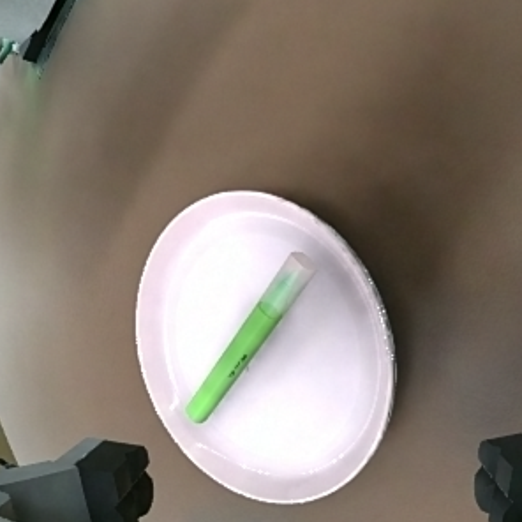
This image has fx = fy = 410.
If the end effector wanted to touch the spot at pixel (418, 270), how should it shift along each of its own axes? right 5 cm / up 4 cm / forward 11 cm
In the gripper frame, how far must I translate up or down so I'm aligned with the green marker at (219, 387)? down 3 cm
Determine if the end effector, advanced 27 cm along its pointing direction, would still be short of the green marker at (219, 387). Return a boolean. false
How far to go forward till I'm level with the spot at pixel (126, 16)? 24 cm
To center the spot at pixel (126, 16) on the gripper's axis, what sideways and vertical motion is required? left 19 cm / up 29 cm
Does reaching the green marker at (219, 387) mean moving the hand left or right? left
